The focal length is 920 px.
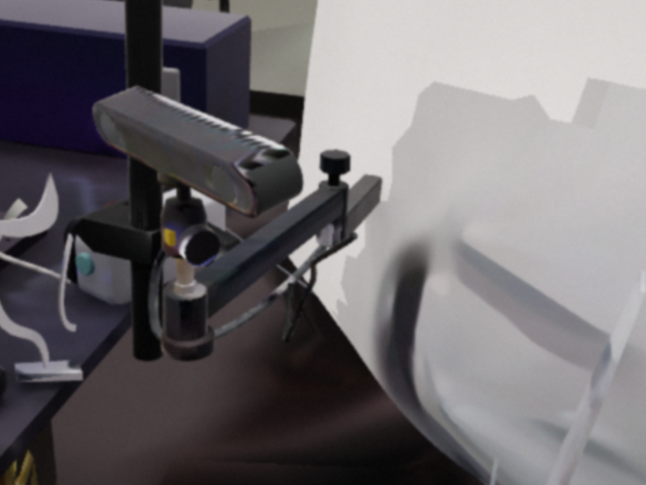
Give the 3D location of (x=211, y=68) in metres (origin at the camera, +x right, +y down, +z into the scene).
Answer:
(-0.144, -0.223, 1.189)

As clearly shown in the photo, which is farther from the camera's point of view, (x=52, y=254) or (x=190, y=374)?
(x=190, y=374)

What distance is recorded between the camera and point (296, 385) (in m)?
2.05

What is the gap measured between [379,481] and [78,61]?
98.7 cm

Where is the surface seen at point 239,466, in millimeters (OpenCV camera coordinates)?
(-163, 437, 1777)

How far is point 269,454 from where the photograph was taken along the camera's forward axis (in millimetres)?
1817

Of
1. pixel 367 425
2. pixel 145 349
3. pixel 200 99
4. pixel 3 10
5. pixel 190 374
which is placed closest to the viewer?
pixel 145 349

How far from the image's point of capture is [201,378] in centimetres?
205.7

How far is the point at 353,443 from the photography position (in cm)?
186.5

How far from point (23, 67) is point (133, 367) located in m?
1.00

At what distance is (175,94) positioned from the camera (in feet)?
3.42

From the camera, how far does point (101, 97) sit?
1.22 meters

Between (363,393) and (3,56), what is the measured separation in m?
1.12

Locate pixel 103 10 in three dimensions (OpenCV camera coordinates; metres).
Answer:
(-0.308, -0.326, 1.301)

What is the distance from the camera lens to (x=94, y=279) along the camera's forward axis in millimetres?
876

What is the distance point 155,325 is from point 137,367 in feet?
4.37

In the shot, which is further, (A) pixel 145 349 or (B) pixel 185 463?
(B) pixel 185 463

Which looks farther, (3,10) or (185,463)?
(185,463)

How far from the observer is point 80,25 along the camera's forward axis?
120.9 centimetres

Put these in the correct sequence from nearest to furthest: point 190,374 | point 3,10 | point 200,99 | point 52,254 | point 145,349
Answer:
point 145,349 < point 52,254 < point 200,99 < point 3,10 < point 190,374

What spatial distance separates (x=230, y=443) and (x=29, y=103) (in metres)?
0.87

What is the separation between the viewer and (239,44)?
50.83 inches

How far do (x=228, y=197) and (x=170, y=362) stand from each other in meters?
1.69
